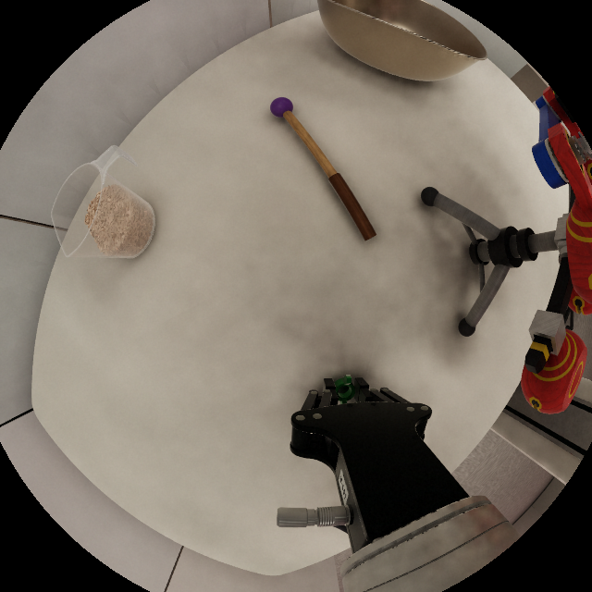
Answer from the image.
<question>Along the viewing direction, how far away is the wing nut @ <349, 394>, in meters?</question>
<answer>0.176</answer>
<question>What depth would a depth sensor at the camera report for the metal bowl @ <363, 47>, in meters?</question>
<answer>0.126</answer>
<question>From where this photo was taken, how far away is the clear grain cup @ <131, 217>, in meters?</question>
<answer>0.136</answer>
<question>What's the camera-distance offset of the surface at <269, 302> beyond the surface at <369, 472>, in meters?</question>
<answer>0.111</answer>
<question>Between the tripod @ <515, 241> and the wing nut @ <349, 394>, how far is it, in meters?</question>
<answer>0.188</answer>
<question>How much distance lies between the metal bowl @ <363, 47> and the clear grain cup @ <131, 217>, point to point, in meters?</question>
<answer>0.280</answer>
